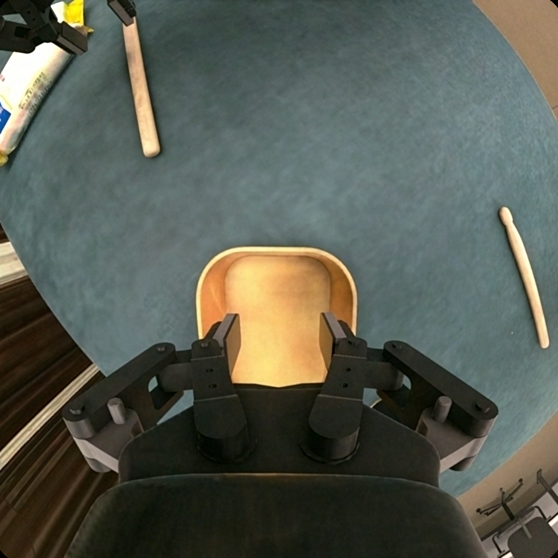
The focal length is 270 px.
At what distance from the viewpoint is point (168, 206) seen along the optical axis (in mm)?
224

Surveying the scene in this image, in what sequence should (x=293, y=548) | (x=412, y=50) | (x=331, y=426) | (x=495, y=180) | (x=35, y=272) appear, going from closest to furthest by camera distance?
1. (x=293, y=548)
2. (x=331, y=426)
3. (x=412, y=50)
4. (x=495, y=180)
5. (x=35, y=272)

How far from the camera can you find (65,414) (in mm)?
56

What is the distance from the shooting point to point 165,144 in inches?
8.28

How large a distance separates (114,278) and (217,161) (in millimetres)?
155

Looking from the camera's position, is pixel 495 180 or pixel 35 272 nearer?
pixel 495 180

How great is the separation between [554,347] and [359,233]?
1.353 feet

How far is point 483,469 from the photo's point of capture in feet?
1.07

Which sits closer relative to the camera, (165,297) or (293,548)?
(293,548)

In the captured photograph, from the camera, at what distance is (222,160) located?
21.5 centimetres

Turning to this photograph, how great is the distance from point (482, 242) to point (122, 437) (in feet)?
1.07

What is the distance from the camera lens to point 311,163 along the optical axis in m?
0.21

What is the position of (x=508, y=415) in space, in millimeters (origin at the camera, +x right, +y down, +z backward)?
(385, 229, -290)

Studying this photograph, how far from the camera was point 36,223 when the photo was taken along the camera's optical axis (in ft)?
0.74

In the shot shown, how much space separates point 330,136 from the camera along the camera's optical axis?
0.21m

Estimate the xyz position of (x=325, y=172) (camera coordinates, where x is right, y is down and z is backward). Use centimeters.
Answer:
(4.0, -9.2, -21.7)

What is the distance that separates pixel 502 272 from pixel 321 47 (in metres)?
0.31
